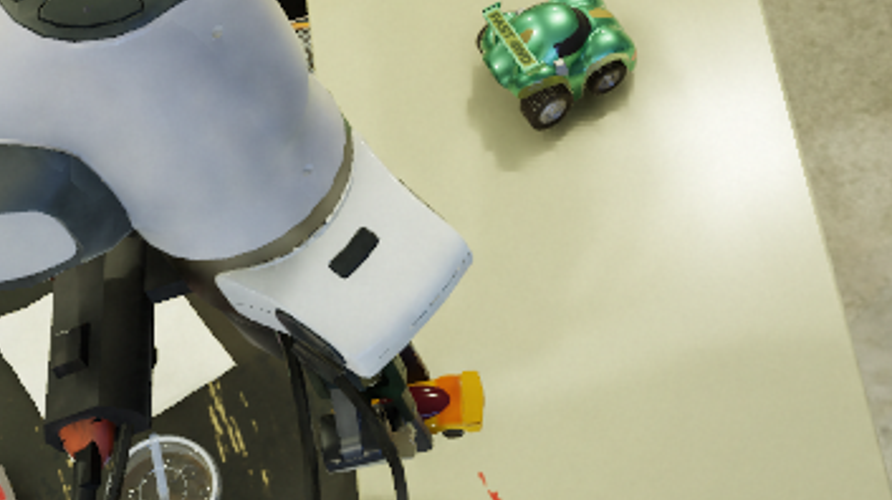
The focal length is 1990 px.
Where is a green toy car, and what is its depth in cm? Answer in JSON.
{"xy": [544, 66], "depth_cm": 105.9}
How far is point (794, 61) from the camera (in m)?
2.53
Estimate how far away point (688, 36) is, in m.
1.13
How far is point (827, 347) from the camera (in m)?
1.02
